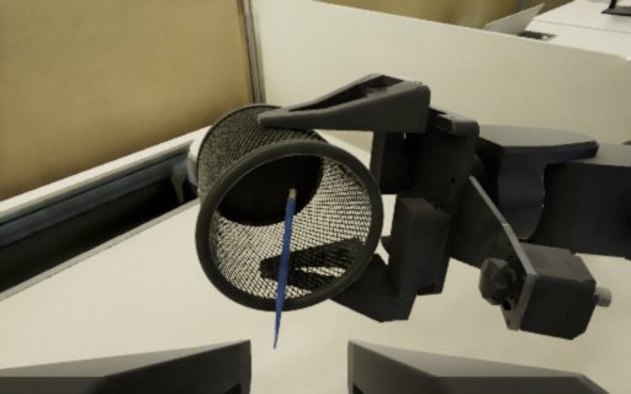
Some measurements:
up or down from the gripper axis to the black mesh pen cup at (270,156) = Up.
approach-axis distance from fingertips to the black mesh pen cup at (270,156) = 0.038m.
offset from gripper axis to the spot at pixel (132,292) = Left: 0.170m and down: 0.053m.
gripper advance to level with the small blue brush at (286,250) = 0.097m.
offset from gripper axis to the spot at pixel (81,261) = Left: 0.239m and down: 0.031m.
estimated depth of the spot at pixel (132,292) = 0.347m.
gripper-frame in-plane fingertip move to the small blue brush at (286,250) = Left: 0.012m and up: 0.015m.
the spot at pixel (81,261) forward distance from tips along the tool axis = 0.268m.
